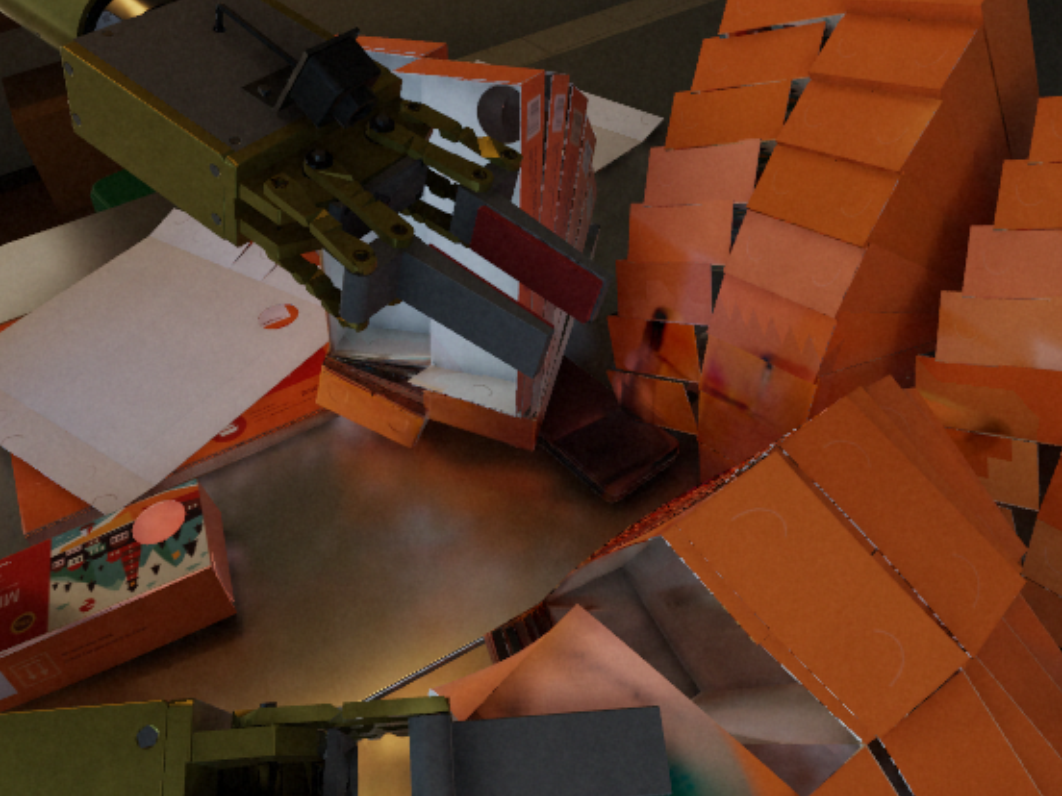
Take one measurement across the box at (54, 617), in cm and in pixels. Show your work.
True size ≈ 10.9 cm
Opposite edges: (25, 548), (80, 680)
Size in the image = √((80 − 25)² + (680 − 548)²) = 143 px
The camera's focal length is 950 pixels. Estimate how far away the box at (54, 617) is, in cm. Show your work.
Distance from the camera = focal length × true size / size in the image = 950 × 10.9 / 143 = 72.4 cm
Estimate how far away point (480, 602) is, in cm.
68.8
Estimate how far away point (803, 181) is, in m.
0.61
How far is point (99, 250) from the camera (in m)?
1.11
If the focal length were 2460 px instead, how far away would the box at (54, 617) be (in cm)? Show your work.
Distance from the camera = focal length × true size / size in the image = 2460 × 10.9 / 143 = 187.5 cm
